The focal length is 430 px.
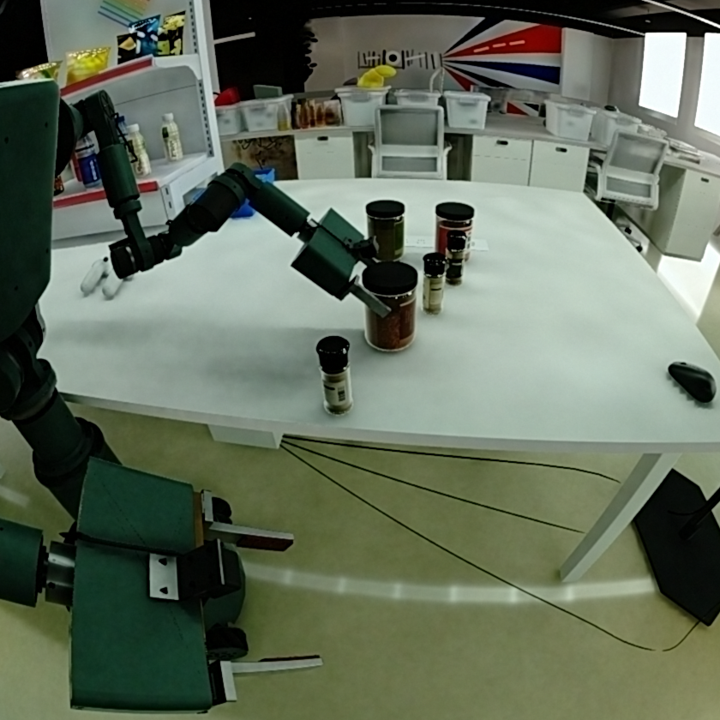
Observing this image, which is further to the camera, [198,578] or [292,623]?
[292,623]

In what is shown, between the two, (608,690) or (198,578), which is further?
(608,690)

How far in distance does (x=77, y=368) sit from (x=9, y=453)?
1375mm

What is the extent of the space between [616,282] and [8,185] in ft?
3.606

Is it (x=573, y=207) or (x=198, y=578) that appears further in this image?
(x=573, y=207)

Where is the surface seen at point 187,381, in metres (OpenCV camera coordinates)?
(-0.276, 0.035, 0.642)

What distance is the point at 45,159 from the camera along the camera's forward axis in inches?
16.21

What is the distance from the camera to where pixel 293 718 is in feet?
2.590

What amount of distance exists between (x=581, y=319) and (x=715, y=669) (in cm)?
116.5

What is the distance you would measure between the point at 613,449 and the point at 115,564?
1.932 feet

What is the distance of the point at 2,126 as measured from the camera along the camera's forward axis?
0.280 metres

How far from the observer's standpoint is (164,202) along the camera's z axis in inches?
45.50

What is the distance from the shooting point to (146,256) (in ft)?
2.326

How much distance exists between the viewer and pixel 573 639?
35.12 inches

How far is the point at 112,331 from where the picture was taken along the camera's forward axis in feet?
2.528

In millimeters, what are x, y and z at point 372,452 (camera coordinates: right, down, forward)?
(44, 322, 1467)

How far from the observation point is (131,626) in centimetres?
16.7
